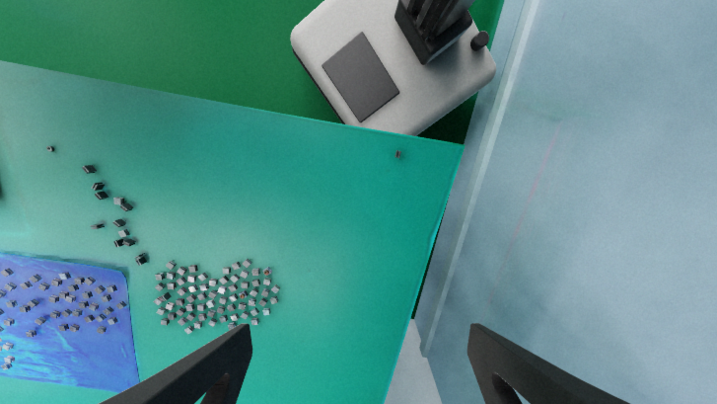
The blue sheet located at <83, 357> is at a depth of 9 inches.
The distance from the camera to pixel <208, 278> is 8 inches.
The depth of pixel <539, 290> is 18 inches.
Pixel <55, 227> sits 7 inches from the camera.
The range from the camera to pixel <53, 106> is 7 inches.
